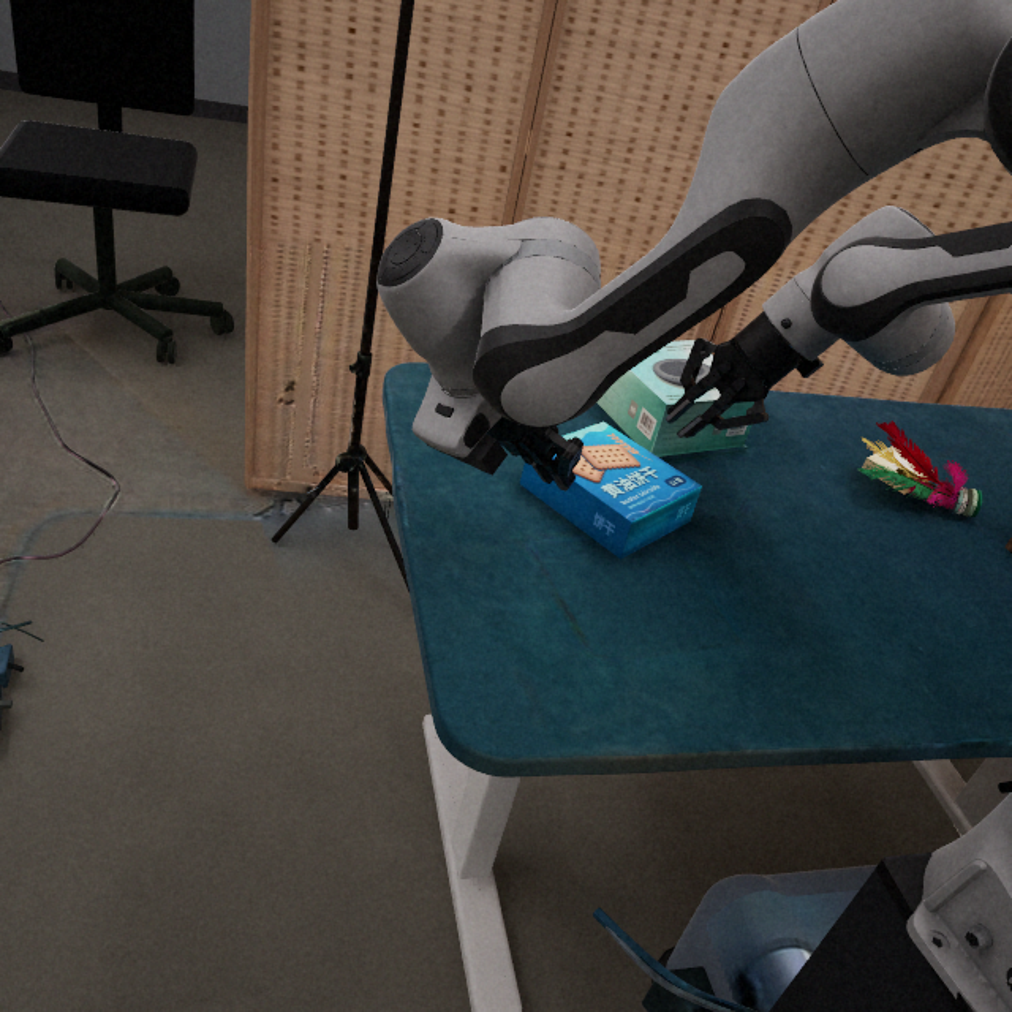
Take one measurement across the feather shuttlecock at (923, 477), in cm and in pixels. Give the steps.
Actual size ≈ 18.3 cm
Edges: (860, 436), (978, 512)
Size in the image = √((978 - 860)² + (512 - 436)²) = 140 px
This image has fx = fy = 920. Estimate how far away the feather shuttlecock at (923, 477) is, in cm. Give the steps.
Depth = focal length · actual size / size in the image = 920 · 18.3 / 140 = 120.3 cm
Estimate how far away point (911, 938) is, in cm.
70.7
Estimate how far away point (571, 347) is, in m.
0.661
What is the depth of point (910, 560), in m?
1.147
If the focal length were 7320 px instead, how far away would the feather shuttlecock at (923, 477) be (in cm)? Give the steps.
Depth = focal length · actual size / size in the image = 7320 · 18.3 / 140 = 956.8 cm
